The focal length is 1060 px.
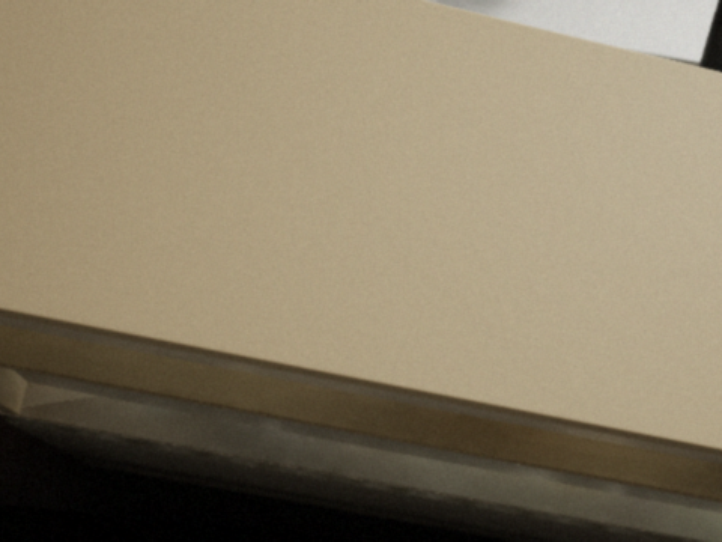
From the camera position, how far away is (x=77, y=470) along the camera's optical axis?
4.010 feet

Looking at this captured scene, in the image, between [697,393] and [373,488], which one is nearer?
[697,393]

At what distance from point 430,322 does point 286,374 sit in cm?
12.5

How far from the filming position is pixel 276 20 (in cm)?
33.6

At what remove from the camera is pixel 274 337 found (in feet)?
1.023

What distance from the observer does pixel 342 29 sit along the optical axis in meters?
0.338

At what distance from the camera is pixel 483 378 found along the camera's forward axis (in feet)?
1.040

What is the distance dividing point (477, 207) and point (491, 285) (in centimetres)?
2.5

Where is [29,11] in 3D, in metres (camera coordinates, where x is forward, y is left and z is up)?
(0.326, 0.100, 0.078)

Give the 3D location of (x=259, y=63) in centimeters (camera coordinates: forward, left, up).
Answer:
(33.1, 3.1, 6.4)

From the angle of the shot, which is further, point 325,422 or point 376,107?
point 325,422

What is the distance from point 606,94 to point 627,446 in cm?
17.9

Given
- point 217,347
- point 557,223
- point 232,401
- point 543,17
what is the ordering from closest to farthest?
point 217,347
point 557,223
point 232,401
point 543,17

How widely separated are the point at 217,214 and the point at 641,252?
13.3 cm

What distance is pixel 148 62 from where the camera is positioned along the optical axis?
0.327 m

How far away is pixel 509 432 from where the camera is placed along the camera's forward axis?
0.453 metres

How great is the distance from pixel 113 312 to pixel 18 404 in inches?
15.94

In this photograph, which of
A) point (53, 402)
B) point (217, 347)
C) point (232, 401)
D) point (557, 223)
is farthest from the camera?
point (53, 402)

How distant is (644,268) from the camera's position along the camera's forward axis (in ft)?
1.090

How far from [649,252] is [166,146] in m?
0.153

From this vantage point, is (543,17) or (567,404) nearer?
(567,404)

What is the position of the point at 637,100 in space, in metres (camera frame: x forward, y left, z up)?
(0.346, -0.091, 0.056)

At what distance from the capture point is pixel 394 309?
12.54 inches
